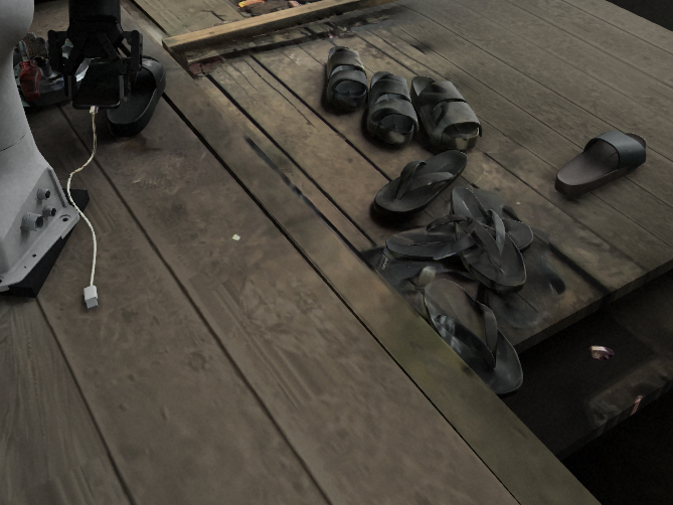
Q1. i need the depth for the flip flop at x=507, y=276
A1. About 1.23 m

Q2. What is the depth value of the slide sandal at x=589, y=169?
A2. About 1.46 m

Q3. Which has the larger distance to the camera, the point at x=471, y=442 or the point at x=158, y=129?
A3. The point at x=158, y=129

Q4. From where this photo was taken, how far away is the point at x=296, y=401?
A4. About 0.85 m

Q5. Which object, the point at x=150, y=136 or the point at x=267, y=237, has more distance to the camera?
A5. The point at x=150, y=136

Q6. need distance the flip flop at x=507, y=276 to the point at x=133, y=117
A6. About 0.67 m

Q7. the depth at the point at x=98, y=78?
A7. About 1.18 m

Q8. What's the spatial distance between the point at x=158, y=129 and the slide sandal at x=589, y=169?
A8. About 0.82 m

